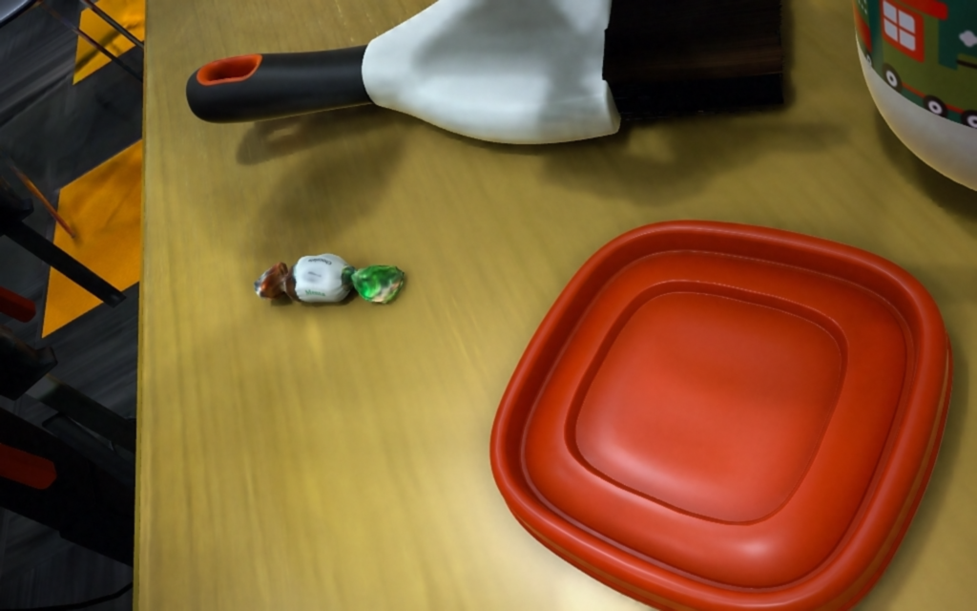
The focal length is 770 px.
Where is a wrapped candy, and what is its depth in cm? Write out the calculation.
Position in the image: (374, 282)
Endpoints: (329, 253), (329, 301)
Apparent span = 301 − 253 = 48 px
Actual span ≈ 1.9 cm
Distance = focal length × actual span / apparent span = 770 × 1.9 / 48 = 30.5 cm
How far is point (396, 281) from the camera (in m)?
0.300
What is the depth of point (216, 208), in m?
0.393
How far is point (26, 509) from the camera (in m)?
0.652
